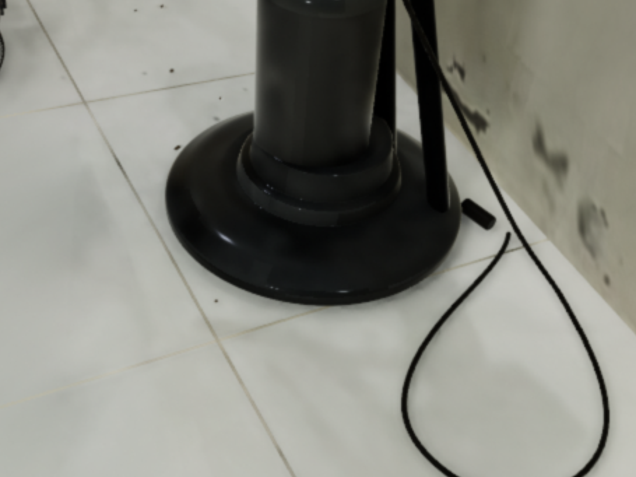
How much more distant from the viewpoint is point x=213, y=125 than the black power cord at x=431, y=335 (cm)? 19 centimeters
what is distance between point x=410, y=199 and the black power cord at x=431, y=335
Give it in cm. 16 centimeters
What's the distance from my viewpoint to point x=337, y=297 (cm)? 100 centimeters
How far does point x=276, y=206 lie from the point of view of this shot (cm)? 103 centimeters
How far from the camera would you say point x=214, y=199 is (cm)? 105 centimeters
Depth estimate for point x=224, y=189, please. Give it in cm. 106 centimeters
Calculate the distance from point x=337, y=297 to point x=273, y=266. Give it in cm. 7 centimeters
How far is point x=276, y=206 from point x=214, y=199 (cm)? 7 centimeters
